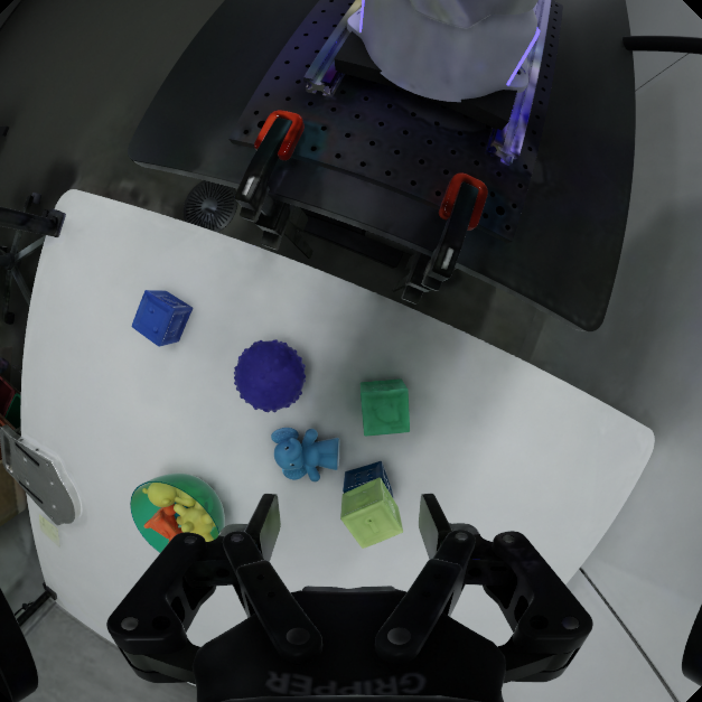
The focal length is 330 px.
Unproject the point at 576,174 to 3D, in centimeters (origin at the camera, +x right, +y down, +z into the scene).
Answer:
(26.0, -20.4, 28.8)

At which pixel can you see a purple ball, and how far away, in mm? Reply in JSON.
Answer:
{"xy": [261, 368], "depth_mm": 345}

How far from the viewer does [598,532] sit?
45.9cm

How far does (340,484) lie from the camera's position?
0.448 metres

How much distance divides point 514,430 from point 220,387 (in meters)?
0.419

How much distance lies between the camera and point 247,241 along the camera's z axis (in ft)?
3.690

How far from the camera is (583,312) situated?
308mm

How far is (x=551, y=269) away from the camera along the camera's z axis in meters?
0.303

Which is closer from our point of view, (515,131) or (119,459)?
(515,131)

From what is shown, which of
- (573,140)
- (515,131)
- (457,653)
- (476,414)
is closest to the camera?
(457,653)

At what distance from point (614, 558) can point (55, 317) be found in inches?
43.89

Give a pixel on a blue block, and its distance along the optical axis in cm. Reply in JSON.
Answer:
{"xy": [153, 316], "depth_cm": 37.0}

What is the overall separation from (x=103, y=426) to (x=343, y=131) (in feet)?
1.838

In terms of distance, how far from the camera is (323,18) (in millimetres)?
256

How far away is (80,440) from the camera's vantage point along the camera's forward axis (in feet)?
1.494

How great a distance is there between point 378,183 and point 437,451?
0.346 meters

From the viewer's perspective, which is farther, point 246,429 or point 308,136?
point 246,429

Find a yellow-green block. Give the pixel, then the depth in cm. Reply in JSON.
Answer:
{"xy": [381, 515], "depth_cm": 34.0}

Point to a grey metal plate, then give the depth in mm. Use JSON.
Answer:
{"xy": [36, 460], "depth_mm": 445}

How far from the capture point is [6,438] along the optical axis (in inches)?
17.84

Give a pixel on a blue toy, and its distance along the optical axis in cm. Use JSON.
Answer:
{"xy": [315, 454], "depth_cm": 41.4}

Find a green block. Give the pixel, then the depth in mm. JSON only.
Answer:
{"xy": [380, 417], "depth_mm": 378}

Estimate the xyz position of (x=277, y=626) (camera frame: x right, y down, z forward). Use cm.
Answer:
(-1.9, 7.1, 6.4)
